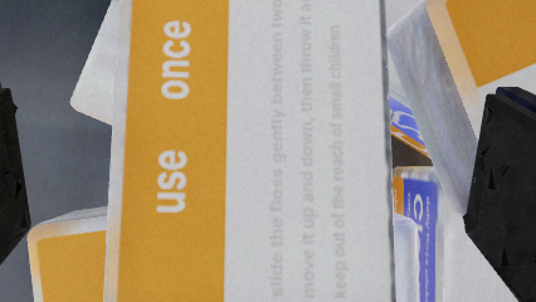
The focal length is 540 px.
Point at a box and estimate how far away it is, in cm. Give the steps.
Location: (244, 169)
Edge pixels: (112, 129), (391, 137)
Span in the image = √((391 - 112)² + (137 - 129)²) = 279 px
Physical span ≈ 5.7 cm
Distance from the camera = focal length · physical span / span in the image = 540 · 5.7 / 279 = 11.0 cm
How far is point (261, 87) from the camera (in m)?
0.11
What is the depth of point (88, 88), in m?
0.15
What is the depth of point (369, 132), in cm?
11.1
